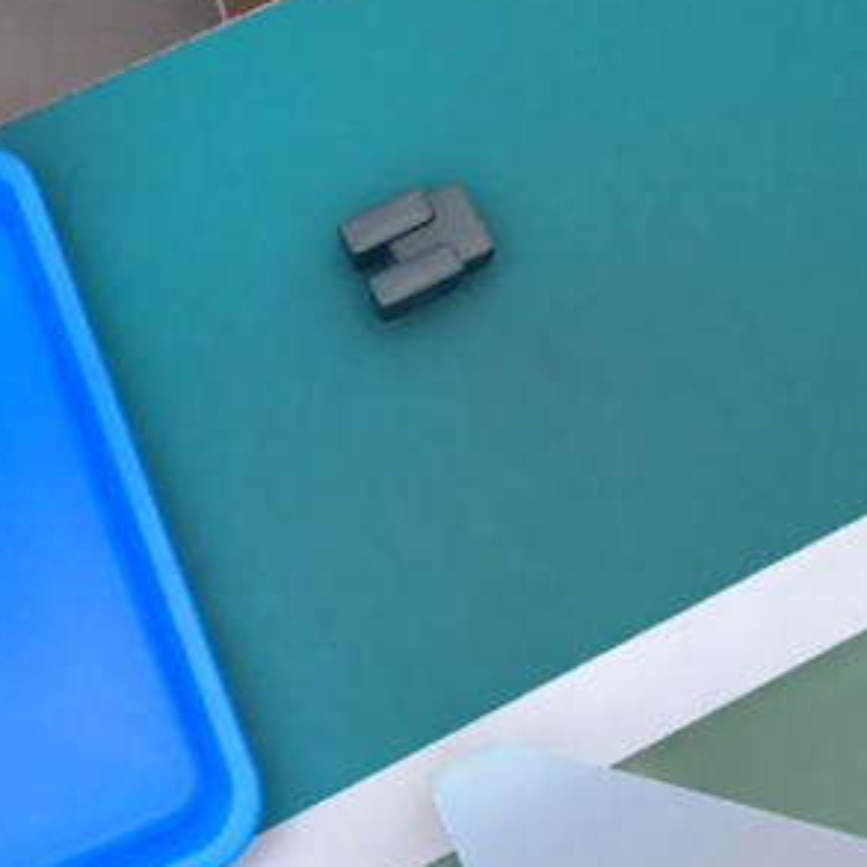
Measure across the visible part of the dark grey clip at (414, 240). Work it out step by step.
True size ≈ 5.0 cm
Endpoints: (392, 195), (442, 295)
Size in the image = √((442 − 392)² + (295 − 195)²) = 112 px
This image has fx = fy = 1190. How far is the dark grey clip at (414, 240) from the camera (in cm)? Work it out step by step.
Distance from the camera = focal length × true size ÷ size in the image = 1190 × 5.0 ÷ 112 = 53.1 cm
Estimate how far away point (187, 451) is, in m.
0.535
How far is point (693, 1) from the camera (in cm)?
59.0
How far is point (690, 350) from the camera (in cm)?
54.1
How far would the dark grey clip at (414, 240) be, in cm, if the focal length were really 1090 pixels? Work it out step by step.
Distance from the camera = focal length × true size ÷ size in the image = 1090 × 5.0 ÷ 112 = 48.7 cm
